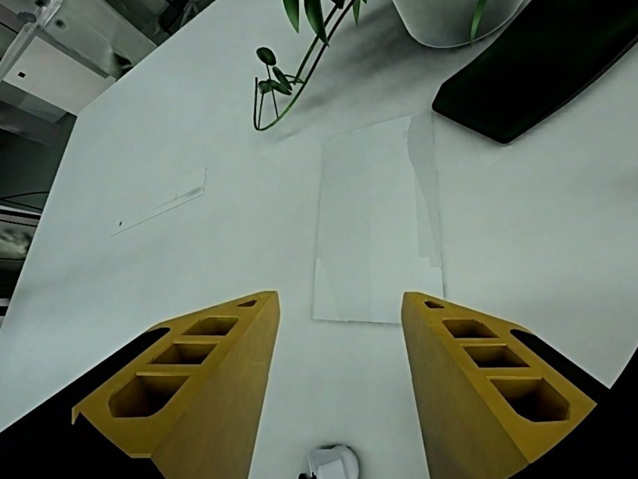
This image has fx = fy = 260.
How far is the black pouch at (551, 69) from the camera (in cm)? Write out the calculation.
Physical size ≈ 9.5 cm
Edges: (509, 24), (575, 96)
Size in pixels = √((575 - 509)² + (96 - 24)²) = 98 px
Depth = focal length × physical size / size in pixels = 260 × 9.5 / 98 = 25.2 cm
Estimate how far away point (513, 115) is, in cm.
24.8
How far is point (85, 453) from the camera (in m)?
0.01
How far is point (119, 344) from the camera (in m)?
0.45
